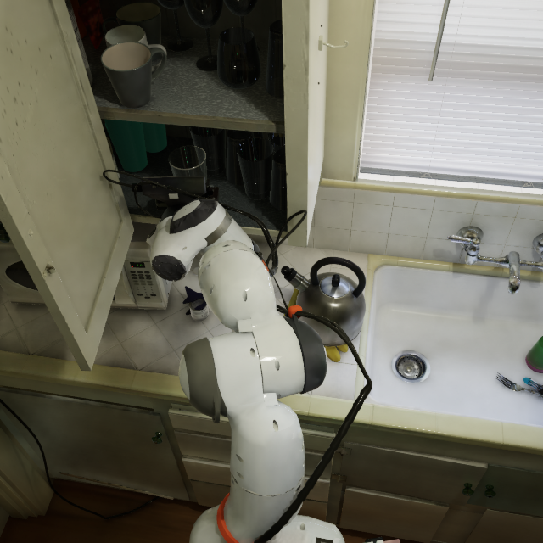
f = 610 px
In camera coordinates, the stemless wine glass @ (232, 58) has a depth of 1.2 meters.
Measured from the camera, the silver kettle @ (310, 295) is 1.6 meters away.
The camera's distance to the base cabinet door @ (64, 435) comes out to 1.9 meters.
